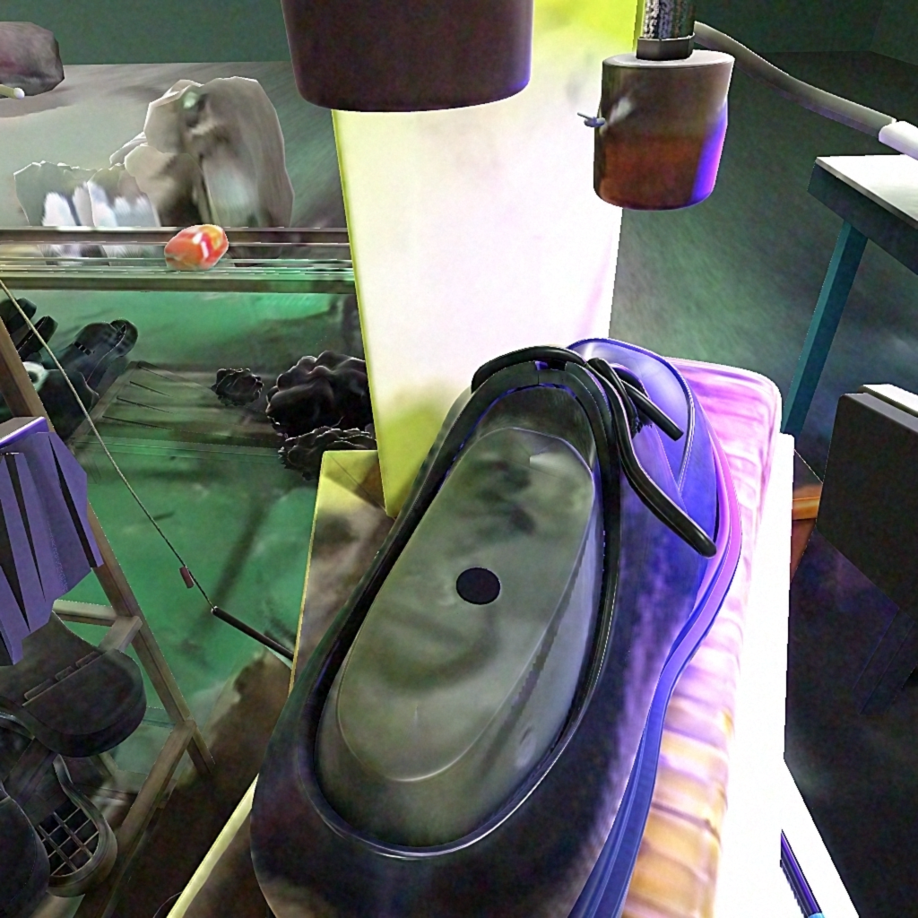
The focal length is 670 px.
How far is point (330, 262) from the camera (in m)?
1.534
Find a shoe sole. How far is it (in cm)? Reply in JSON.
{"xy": [99, 342], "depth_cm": 180.2}
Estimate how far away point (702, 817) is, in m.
0.208
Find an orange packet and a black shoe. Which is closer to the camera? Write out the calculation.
Orange packet: at (204, 240), depth ~ 149.9 cm
Black shoe: at (483, 746), depth ~ 11.7 cm
Depths: 11.7 < 149.9
Answer: black shoe
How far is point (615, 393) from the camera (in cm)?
16.5
